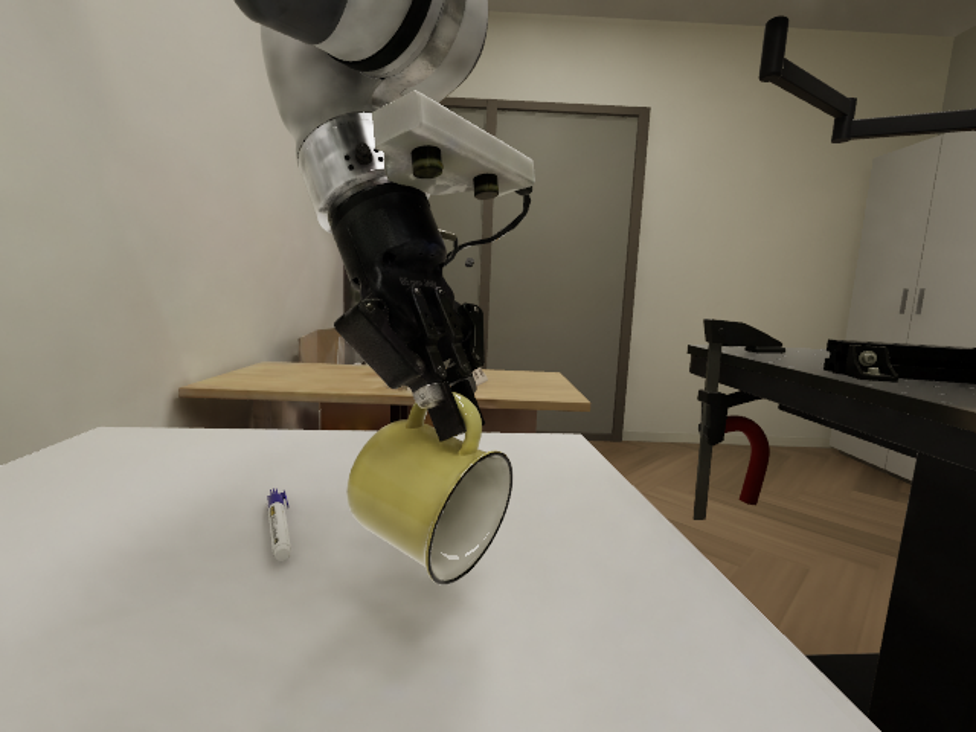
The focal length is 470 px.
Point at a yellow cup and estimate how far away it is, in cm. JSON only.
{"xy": [433, 494], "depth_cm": 30.0}
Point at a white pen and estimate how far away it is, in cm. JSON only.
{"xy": [282, 545], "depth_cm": 41.2}
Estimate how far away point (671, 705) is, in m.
0.284
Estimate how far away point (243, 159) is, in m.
1.730
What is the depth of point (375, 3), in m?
0.263
